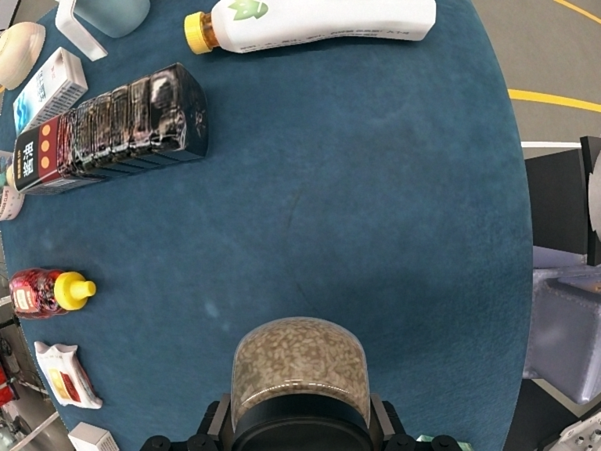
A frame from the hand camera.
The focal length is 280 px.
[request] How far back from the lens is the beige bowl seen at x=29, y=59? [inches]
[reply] 8.7 in, roughly.
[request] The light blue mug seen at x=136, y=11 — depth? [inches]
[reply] Approximately 8.2 in.
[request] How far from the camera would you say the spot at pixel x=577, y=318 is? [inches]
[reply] Around 10.6 in.
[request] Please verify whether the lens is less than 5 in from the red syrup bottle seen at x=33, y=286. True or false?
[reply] False.
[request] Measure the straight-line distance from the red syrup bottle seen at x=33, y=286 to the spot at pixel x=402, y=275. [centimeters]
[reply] That's roughly 39.5 cm.
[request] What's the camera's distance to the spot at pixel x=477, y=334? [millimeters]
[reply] 243 mm or so.
